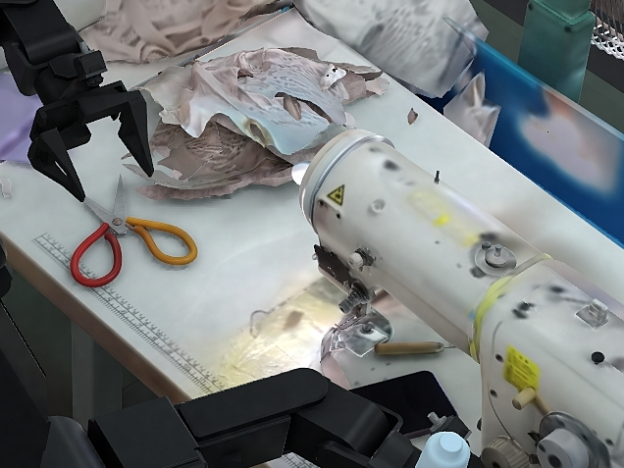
Q1. Need depth of the crumpled pinkish fabric at (253,104) from the camera. [m]
A1. 2.39

Q2. camera to the surface at (56,112) longer than camera to the standing fan at (546,25)?
A2. nope

Q3. Camera distance of the wooden handled awl at (433,348) in m?
A3. 2.21

Q4. how far between the crumpled pinkish fabric at (253,104) and the surface at (613,315)
[m]
A4. 0.60

Q5. The surface at (170,225): how much farther than the surface at (536,316) in m?
A5. 0.38

Q6. Where along the depth axis is the surface at (28,78), counting from the camera in m?
A6. 2.20

Q7. From the camera, how far is the surface at (613,315) in m?
A7. 1.96

Q8. Depth reading at the surface at (410,422) in m?
A8. 2.14

